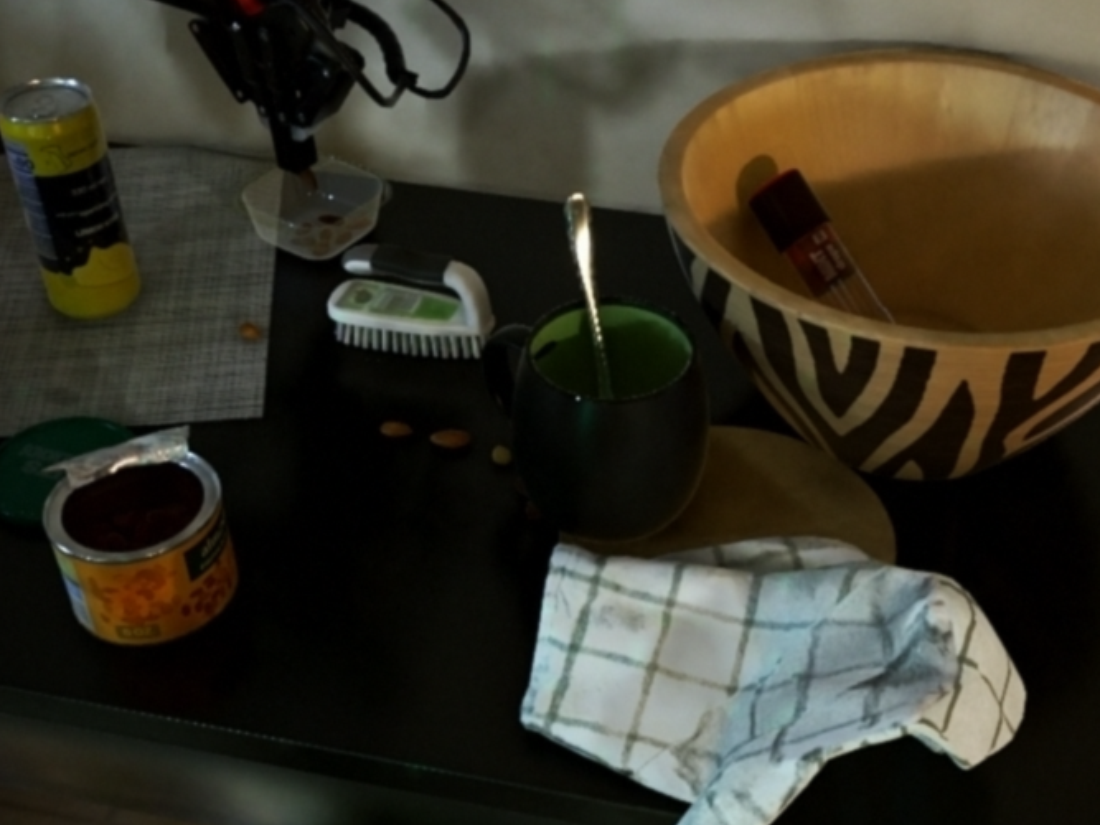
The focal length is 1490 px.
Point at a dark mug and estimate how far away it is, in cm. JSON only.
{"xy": [620, 446], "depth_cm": 73.5}
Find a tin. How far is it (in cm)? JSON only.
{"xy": [127, 477], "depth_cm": 78.6}
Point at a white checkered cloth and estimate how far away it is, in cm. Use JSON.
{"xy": [744, 683], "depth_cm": 71.7}
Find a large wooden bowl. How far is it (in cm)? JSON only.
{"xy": [958, 185], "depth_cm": 95.4}
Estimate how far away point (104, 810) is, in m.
1.559
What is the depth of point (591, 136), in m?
1.058
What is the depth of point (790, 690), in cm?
68.2
